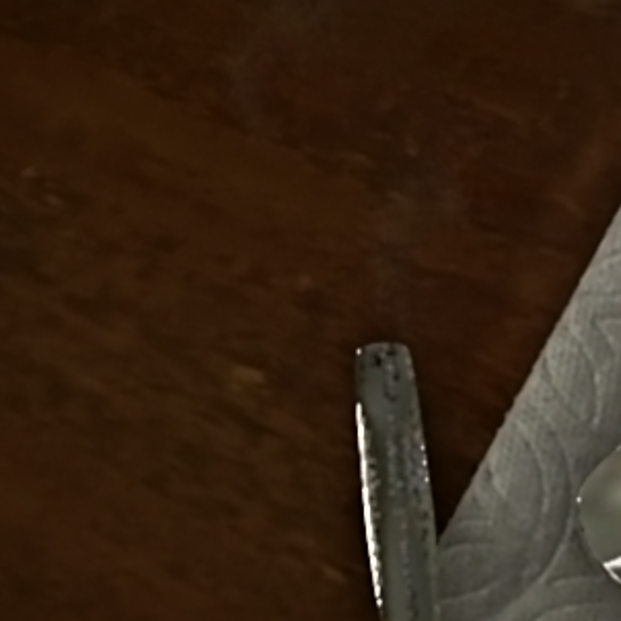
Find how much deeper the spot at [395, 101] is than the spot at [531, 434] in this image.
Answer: Around 1.6 inches.
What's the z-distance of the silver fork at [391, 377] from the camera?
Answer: Around 11.0 inches.
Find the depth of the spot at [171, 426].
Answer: Around 11.2 inches.
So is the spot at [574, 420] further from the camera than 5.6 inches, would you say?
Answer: Yes.
